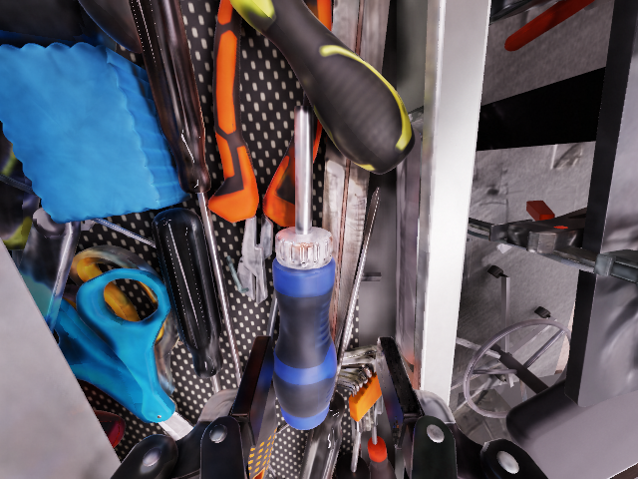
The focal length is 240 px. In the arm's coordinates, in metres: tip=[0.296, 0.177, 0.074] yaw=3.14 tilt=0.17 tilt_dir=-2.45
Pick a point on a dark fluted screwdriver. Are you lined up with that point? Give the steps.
Dark fluted screwdriver: pixel (180, 98)
Going straight down, the gripper lands at: (322, 336)
Error right in the image ~ -0.060 m
Error up in the image ~ 0.119 m
Image right, in the arm's axes = (cos(yaw), sin(yaw)) = (cos(3.14), sin(3.14)) = (-1.000, 0.002)
Image up, in the arm's axes = (-sin(yaw), cos(yaw)) = (-0.002, -1.000)
Move = error right * image right + error up * image up = -0.060 * (-1.000, 0.002) + 0.119 * (-0.002, -1.000) = (0.060, -0.119) m
Target = tip + move = (0.296, 0.177) + (0.060, -0.119) = (0.356, 0.058) m
Distance to move = sqrt(0.060**2 + (-0.119)**2) = 0.133 m
Lined up (within 0.02 m)? 0.133 >= 0.02, so no
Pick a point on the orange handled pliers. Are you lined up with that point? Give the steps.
Orange handled pliers: pixel (241, 190)
Going straight down, the gripper lands at: (322, 336)
Error right in the image ~ -0.039 m
Error up in the image ~ 0.078 m
Image right, in the arm's axes = (cos(yaw), sin(yaw)) = (cos(3.14), sin(3.14)) = (-1.000, 0.002)
Image up, in the arm's axes = (-sin(yaw), cos(yaw)) = (-0.002, -1.000)
Move = error right * image right + error up * image up = -0.039 * (-1.000, 0.002) + 0.078 * (-0.002, -1.000) = (0.039, -0.078) m
Target = tip + move = (0.296, 0.177) + (0.039, -0.078) = (0.335, 0.099) m
Distance to move = sqrt(0.039**2 + (-0.078)**2) = 0.087 m
Lined up (within 0.02 m)? 0.087 >= 0.02, so no
